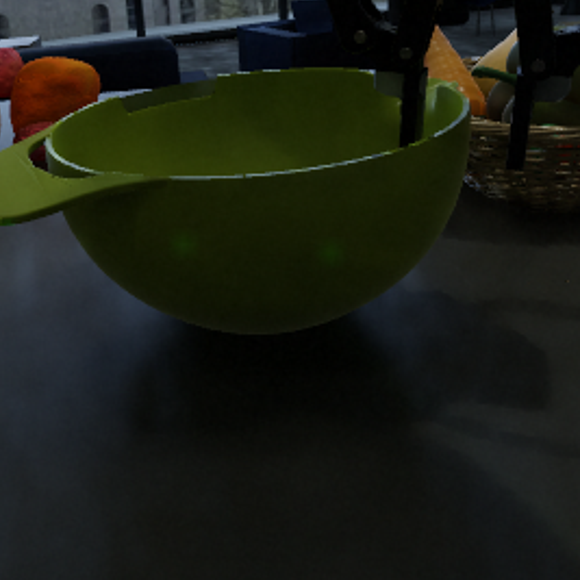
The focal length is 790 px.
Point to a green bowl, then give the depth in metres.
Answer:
(283, 168), 0.440 metres

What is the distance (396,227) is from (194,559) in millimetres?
133

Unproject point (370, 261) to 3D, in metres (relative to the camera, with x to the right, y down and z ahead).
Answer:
(0.028, -0.012, 0.302)

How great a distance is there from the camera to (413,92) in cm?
31.7

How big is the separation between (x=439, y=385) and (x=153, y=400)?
0.364 ft

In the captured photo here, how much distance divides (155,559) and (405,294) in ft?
0.63

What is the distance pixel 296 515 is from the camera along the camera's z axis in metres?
0.26

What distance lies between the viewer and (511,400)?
315 mm

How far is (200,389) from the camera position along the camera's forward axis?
324mm

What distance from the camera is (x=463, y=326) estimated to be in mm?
365

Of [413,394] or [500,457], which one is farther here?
[413,394]

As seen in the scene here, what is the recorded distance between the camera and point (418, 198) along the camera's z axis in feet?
0.98

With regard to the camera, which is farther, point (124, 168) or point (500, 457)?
point (124, 168)

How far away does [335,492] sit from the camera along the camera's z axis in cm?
27.1

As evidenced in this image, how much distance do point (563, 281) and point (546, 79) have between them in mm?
129

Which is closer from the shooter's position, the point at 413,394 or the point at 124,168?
the point at 413,394

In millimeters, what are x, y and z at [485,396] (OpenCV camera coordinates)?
(71, 37, 318)

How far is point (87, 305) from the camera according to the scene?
0.39 m
